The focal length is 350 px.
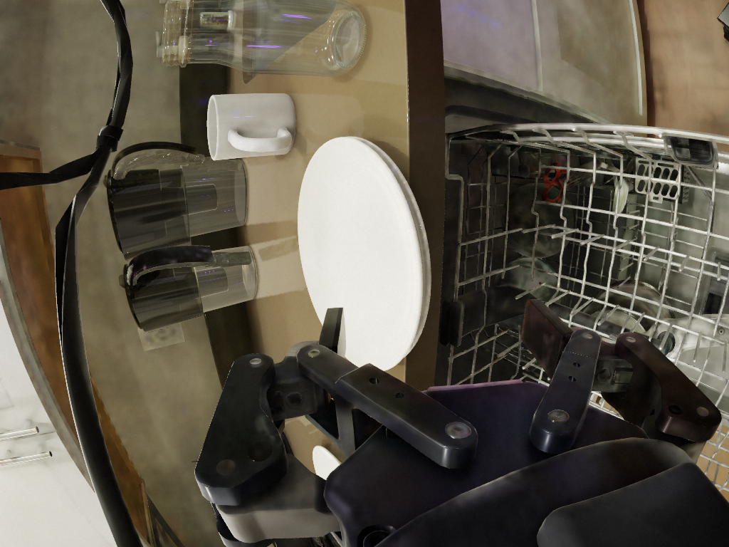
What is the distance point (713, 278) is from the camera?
19.80 inches

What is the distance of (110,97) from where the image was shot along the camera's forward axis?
55.6 centimetres

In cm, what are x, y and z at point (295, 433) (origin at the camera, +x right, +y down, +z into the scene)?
(-15.1, 35.0, 71.4)

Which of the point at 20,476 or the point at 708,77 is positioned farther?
the point at 708,77

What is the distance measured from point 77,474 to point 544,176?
1.060 m

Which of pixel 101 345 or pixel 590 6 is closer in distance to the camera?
pixel 590 6

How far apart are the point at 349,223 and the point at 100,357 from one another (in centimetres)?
77.1

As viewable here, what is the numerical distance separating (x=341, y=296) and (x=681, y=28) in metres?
1.102

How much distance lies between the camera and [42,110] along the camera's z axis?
471mm

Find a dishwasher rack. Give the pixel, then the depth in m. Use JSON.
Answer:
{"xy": [709, 333], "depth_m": 0.304}

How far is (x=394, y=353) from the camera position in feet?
0.864

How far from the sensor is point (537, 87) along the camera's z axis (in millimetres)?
338

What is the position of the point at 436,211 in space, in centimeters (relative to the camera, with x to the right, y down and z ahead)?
(5.7, -4.9, 27.7)

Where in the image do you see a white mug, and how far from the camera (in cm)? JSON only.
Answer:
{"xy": [263, 136], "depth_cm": 38.5}

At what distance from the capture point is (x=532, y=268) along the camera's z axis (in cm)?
51.6

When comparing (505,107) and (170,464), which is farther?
(170,464)

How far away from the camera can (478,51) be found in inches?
10.88

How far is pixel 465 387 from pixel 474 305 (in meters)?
0.426

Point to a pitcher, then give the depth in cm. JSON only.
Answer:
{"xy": [144, 194], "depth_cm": 52.2}

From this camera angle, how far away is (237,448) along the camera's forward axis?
70 mm
